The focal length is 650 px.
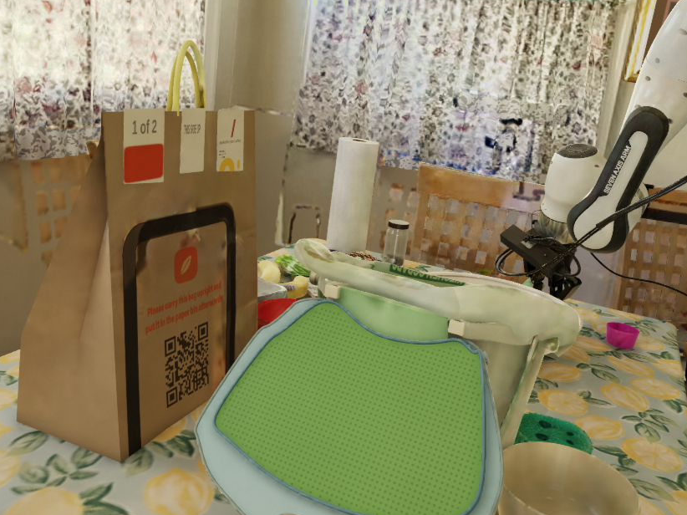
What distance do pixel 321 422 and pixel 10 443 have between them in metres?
0.375

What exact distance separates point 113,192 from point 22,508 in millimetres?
313

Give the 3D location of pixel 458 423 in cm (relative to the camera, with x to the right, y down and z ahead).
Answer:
(9.9, 14.2, 56.3)

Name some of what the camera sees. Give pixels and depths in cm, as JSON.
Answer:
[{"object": "clear jar", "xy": [397, 249], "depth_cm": 154.1}, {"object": "paper towel roll", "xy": [357, 210], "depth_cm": 155.0}]

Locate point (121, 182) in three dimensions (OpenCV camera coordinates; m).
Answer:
(-0.225, -0.076, 0.673)

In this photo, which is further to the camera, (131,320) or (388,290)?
(131,320)

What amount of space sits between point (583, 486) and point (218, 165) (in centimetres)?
56.9

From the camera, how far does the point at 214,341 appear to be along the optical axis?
86.0cm

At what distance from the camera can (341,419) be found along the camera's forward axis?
594 millimetres

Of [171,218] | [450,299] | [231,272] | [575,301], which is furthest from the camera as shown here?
[575,301]

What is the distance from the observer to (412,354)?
0.606 m

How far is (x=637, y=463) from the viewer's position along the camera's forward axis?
0.839 m

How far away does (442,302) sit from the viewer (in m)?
0.609

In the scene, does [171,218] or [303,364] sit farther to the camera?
[171,218]

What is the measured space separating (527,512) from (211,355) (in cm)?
43.5

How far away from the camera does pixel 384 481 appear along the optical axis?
556 millimetres

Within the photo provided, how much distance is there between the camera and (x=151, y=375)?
29.77 inches

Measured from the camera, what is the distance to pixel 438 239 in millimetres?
1930
